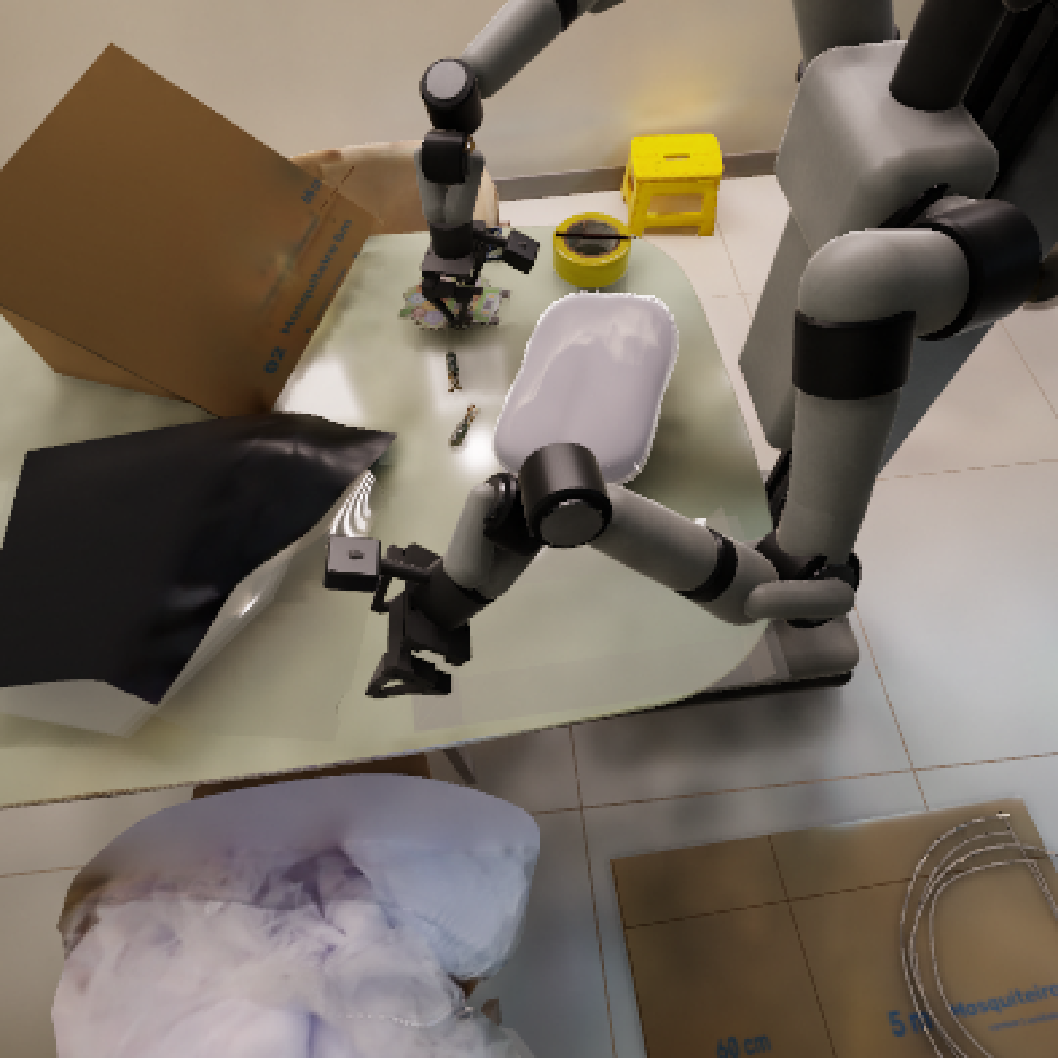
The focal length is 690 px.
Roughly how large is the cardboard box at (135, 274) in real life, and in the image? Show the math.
True size: about 42.6 cm
Opposite edges: (70, 375), (234, 123)
Apparent size = sqrt((234 - 70)^2 + (375 - 123)^2) = 301 px
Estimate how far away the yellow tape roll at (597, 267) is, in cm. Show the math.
True size: about 11.4 cm
Opposite edges: (553, 249), (631, 249)
Apparent size = 631 - 553 = 78 px
Distance = focal length * true size / apparent size = 690 * 11.4 / 78 = 100.8 cm
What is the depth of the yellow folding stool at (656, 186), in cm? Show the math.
True size: about 30.7 cm
Opposite edges: (622, 186), (718, 186)
Apparent size = 718 - 622 = 96 px
Distance = focal length * true size / apparent size = 690 * 30.7 / 96 = 220.7 cm
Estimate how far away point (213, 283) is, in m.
0.93
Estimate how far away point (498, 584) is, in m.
0.56
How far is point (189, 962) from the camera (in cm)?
68.8
